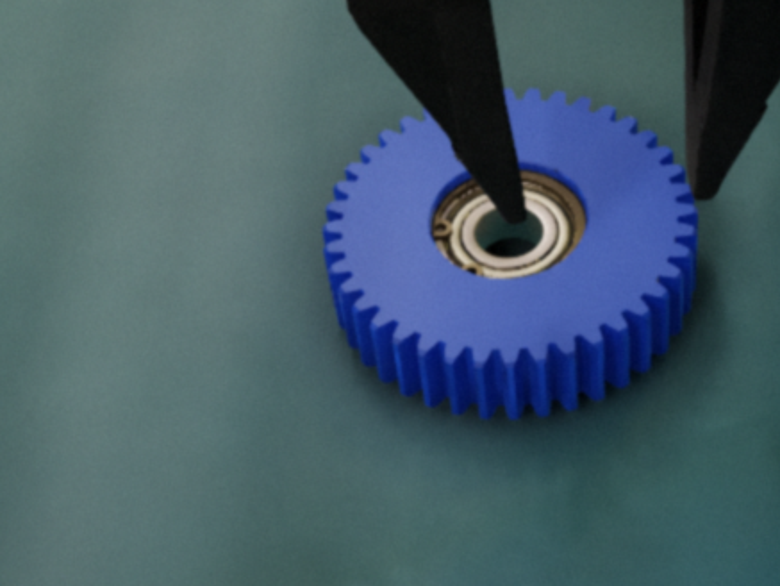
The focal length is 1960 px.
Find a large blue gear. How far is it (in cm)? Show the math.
Position in the image: (630, 245)
Opposite edges: (332, 294), (697, 215)
Span in the image = sqrt((697 - 332)^2 + (294 - 215)^2) = 373 px
Real span ≈ 8.3 cm
Distance = focal length * real span / span in the image = 1960 * 8.3 / 373 = 43.6 cm
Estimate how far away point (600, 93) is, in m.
0.487
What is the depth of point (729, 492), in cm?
41.2
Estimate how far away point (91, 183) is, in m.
0.487
